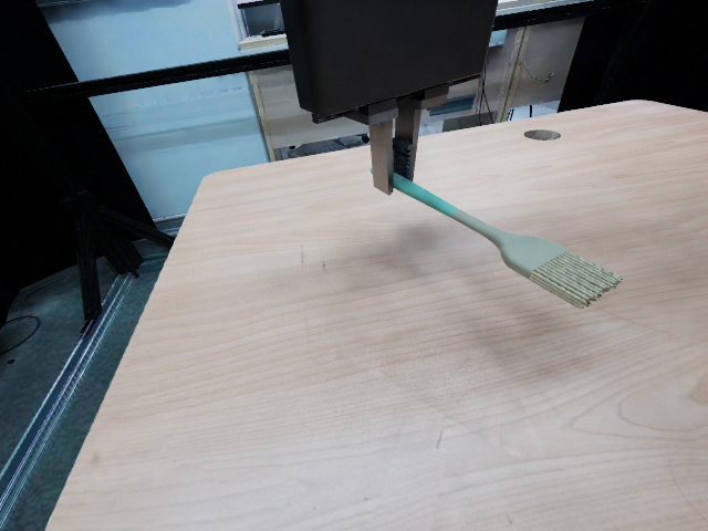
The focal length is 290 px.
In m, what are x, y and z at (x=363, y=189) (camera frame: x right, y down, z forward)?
(0.008, -0.101, 0.391)

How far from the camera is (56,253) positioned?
41.67 inches

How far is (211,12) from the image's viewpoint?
1032 millimetres

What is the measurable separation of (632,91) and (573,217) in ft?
5.106

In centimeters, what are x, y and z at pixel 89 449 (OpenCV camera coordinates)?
(-16.1, 11.1, 16.0)

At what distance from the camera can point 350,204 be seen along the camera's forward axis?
0.365m

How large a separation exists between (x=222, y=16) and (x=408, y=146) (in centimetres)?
128.2

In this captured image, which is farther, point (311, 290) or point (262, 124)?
point (262, 124)

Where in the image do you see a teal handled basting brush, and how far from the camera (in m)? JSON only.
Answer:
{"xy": [526, 251], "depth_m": 0.176}

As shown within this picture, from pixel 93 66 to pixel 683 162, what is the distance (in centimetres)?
166.7

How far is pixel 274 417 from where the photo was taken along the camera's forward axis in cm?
17.3

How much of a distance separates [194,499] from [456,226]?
30.1 cm

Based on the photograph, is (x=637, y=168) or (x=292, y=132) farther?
(x=292, y=132)

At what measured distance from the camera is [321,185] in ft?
1.348

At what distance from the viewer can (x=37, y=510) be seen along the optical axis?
1.983 ft

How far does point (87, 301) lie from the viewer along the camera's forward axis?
3.203ft

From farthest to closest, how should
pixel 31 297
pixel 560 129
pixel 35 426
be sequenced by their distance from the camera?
1. pixel 31 297
2. pixel 35 426
3. pixel 560 129

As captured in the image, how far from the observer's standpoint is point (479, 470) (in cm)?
15.3
